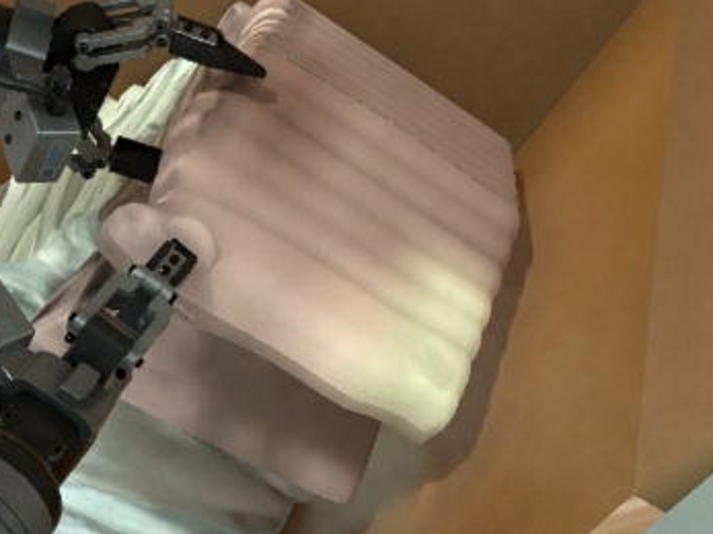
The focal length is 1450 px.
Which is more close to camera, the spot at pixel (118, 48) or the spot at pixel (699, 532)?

the spot at pixel (118, 48)

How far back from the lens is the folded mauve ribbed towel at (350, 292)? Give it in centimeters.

around 83.0 centimeters

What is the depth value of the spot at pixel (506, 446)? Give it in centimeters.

around 82.2 centimeters

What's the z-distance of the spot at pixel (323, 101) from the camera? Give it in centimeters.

around 91.2 centimeters

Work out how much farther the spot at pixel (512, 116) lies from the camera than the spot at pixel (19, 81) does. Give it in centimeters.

around 37.8 centimeters

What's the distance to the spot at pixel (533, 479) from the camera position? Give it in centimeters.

around 75.6 centimeters

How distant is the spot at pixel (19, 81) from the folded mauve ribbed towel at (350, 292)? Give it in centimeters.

around 21.3 centimeters

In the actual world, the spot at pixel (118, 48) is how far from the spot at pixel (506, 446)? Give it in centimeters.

around 31.7 centimeters

